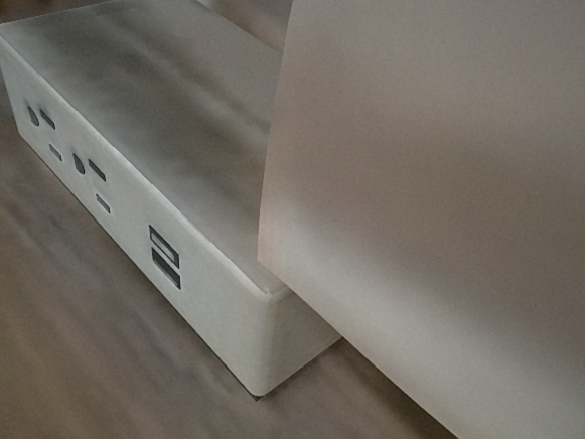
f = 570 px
> Find the depth of the spot at [274, 381]. Answer in a sentence.
The image puts the spot at [274, 381] at a depth of 14.3 centimeters.
> The spot at [41, 261] — depth? Answer in a sentence.
In this image, the depth of the spot at [41, 261] is roughly 17.8 centimeters.
> Any idea how far the spot at [136, 344] is from the spot at [274, 381]? Answer in a sentence.
The estimated distance from the spot at [274, 381] to the spot at [136, 344] is 4.2 centimeters.
> From where this photo was taken, how far away is the spot at [29, 154]? Answer in a sentence.
The spot at [29, 154] sits 21.2 centimeters from the camera.
> the depth at the spot at [136, 344]? Answer in a sentence.
In this image, the depth of the spot at [136, 344] is roughly 15.9 centimeters.
> distance camera the spot at [224, 416]
Answer in a sentence.
From where the picture was taken, the spot at [224, 416] is about 14.6 centimeters away.
> How far is the spot at [103, 329] from where the picture was taken? Answer in a sentence.
In this image, the depth of the spot at [103, 329] is roughly 16.2 centimeters.
> What's the depth to the spot at [156, 323]? Answer in a sentence.
The image puts the spot at [156, 323] at a depth of 16.4 centimeters.
